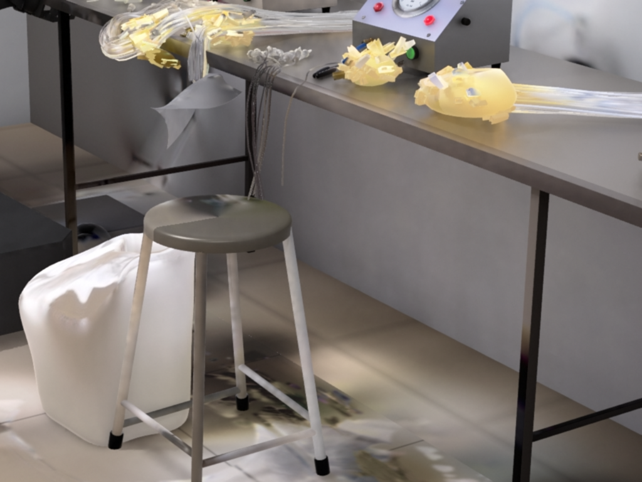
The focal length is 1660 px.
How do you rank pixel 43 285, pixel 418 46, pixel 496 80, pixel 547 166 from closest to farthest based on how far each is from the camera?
pixel 547 166 → pixel 496 80 → pixel 418 46 → pixel 43 285

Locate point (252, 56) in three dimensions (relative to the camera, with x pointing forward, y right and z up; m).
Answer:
(3.514, -0.145, 0.390)

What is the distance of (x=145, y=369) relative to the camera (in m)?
3.571

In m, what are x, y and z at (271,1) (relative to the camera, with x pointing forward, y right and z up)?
(3.918, -0.116, 0.565)

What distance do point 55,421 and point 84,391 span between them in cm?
18.6

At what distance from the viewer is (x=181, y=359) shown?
362.0 cm

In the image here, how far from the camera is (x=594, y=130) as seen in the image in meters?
3.059

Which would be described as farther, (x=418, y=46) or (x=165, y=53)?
(x=165, y=53)

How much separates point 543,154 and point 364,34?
28.92 inches

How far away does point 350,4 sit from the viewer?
416.0cm

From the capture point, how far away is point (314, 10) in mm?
4067

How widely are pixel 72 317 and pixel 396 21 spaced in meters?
0.917

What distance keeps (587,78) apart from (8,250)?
1.461 meters

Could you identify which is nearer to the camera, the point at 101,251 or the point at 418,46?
the point at 418,46

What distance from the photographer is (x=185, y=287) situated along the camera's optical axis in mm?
3584

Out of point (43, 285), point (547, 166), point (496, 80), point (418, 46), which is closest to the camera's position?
point (547, 166)

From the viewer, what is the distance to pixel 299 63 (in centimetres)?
352.7

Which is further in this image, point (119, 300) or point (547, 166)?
point (119, 300)

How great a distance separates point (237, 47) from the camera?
12.007ft

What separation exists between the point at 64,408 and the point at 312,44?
38.27 inches

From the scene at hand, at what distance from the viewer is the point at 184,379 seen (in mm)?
3644

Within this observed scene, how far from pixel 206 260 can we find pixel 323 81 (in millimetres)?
459

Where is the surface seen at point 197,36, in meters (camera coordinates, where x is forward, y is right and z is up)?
(3.617, -0.269, 0.445)
